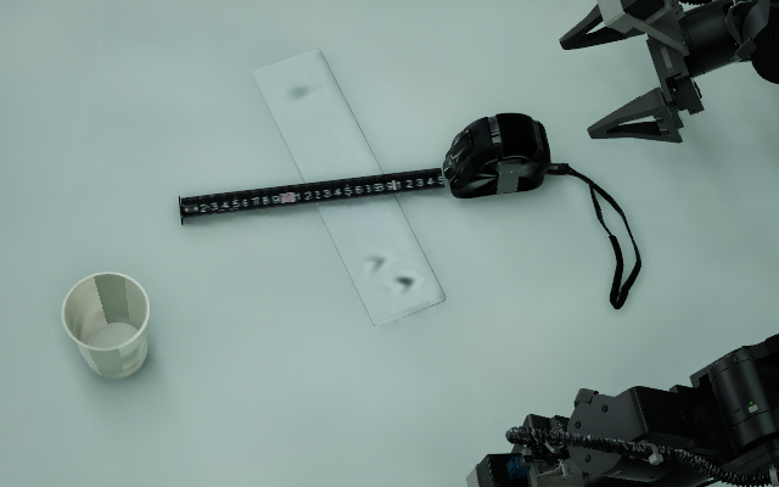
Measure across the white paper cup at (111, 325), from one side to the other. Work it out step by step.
True span ~ 7.1 cm
Edges: (63, 325), (147, 325)
Span in the image = 147 - 63 = 84 px
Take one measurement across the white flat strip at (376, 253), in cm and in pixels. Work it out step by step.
True span ~ 7.1 cm
Edges: (345, 269), (414, 235)
Span in the image = sqrt((414 - 345)**2 + (269 - 235)**2) = 77 px
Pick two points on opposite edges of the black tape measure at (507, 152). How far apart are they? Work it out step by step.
True span ~ 9.7 cm
Edges: (444, 161), (549, 147)
Span in the image = sqrt((549 - 444)**2 + (161 - 147)**2) = 106 px
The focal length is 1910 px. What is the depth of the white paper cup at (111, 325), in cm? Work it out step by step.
Distance = focal length * true span / span in the image = 1910 * 7.1 / 84 = 161.4 cm
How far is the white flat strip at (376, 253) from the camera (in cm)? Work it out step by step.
Distance = focal length * true span / span in the image = 1910 * 7.1 / 77 = 176.1 cm
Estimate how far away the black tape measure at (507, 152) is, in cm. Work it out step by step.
Distance = focal length * true span / span in the image = 1910 * 9.7 / 106 = 174.8 cm
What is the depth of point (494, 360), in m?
1.678
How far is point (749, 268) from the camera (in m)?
1.725
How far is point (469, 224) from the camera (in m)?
1.744
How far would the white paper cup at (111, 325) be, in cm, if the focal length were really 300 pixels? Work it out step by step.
Distance = focal length * true span / span in the image = 300 * 7.1 / 84 = 25.4 cm
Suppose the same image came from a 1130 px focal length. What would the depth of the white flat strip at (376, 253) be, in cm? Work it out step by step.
Distance = focal length * true span / span in the image = 1130 * 7.1 / 77 = 104.2 cm
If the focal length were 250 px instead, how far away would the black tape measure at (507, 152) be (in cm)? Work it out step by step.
Distance = focal length * true span / span in the image = 250 * 9.7 / 106 = 22.9 cm
